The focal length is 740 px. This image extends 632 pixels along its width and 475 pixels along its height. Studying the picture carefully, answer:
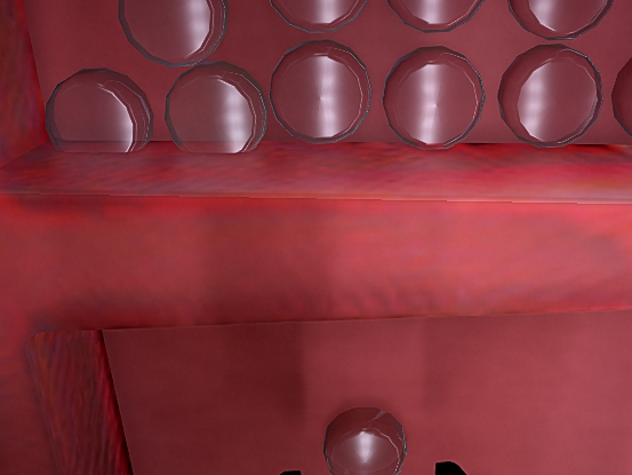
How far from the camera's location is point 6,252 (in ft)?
0.305

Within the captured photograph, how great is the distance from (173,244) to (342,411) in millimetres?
51

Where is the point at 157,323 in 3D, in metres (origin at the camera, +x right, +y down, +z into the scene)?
(-0.020, 0.011, 0.095)

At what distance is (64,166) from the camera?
3.89 inches

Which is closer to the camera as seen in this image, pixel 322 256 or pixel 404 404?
pixel 322 256

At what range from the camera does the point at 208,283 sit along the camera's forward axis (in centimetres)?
9.3

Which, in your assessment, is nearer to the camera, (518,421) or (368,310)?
(368,310)

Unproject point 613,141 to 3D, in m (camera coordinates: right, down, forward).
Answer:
(0.044, -0.014, 0.107)

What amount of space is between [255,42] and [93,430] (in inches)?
2.53

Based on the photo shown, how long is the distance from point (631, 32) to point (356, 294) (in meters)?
0.054

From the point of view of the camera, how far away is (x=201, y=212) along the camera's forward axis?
0.293ft

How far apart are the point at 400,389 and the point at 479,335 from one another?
1.6 centimetres

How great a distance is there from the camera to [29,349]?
3.88 inches

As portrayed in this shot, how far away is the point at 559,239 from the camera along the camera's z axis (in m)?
0.088

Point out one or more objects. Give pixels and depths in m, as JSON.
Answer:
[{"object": "small clear disc", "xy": [348, 448], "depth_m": 0.123}]

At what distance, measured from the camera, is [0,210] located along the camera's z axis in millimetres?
91

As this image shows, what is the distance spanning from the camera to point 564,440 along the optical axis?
0.128 meters
